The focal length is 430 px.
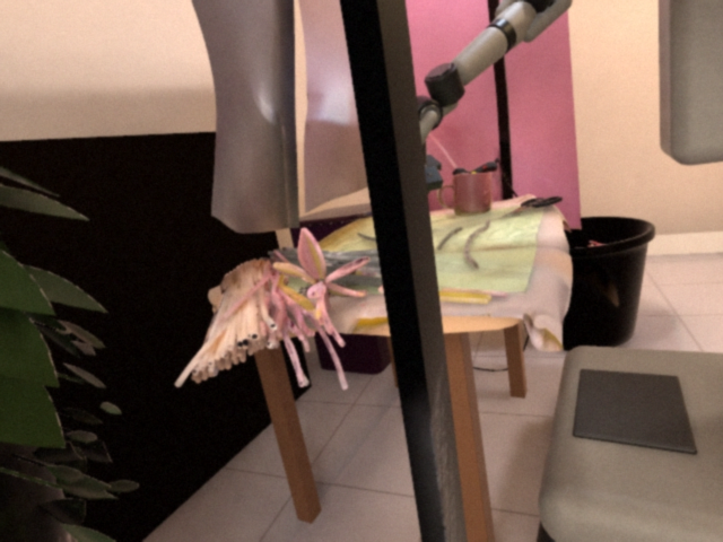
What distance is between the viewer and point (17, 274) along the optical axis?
0.256 m

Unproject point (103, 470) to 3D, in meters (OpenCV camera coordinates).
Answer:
(-0.482, 0.372, 0.804)

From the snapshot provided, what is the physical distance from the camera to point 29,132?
37.13 inches

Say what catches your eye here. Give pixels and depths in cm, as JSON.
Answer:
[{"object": "dark handled scissors", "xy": [538, 202], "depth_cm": 94.1}, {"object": "dark purple container", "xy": [315, 219], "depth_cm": 127.6}, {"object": "reddish-pink mug", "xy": [467, 195], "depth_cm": 97.4}]

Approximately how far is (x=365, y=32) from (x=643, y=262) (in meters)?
1.232

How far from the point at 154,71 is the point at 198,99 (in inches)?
5.90

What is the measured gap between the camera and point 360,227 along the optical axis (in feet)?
3.489

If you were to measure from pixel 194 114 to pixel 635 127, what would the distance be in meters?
1.785

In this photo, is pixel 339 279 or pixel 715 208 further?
pixel 715 208

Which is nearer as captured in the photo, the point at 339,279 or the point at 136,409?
the point at 339,279

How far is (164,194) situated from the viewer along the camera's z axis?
3.055ft

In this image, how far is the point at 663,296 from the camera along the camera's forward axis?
1.526m

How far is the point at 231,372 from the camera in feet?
3.528

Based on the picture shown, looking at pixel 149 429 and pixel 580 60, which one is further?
pixel 580 60

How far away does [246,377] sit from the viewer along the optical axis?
1.121m

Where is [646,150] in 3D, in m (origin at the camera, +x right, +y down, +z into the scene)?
(1.237, -0.522, 1.867)

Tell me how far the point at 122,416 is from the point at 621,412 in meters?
0.887

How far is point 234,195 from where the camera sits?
0.519 metres
